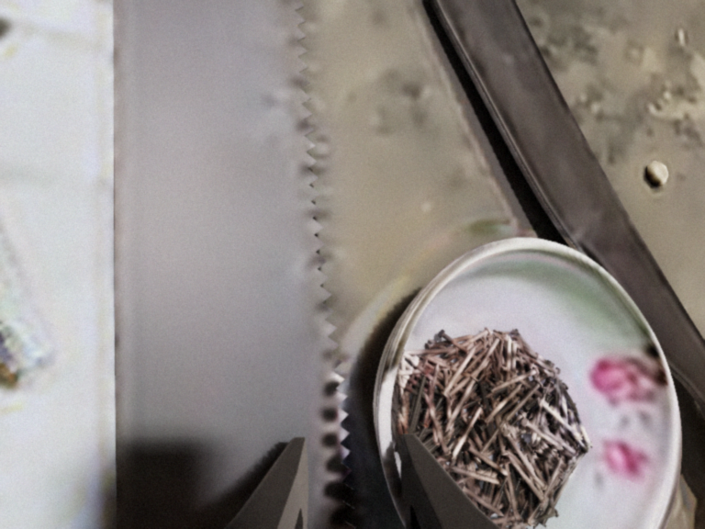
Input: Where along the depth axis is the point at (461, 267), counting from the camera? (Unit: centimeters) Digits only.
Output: 11.7
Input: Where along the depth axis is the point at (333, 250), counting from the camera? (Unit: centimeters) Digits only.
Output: 13.9
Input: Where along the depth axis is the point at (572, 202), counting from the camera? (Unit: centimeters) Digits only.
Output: 16.1
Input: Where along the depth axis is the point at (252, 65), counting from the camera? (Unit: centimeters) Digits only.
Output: 13.0
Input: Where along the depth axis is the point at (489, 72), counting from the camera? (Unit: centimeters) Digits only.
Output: 15.9
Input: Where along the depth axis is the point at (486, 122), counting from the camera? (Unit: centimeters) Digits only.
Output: 16.6
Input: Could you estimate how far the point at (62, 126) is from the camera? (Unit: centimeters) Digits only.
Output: 11.0
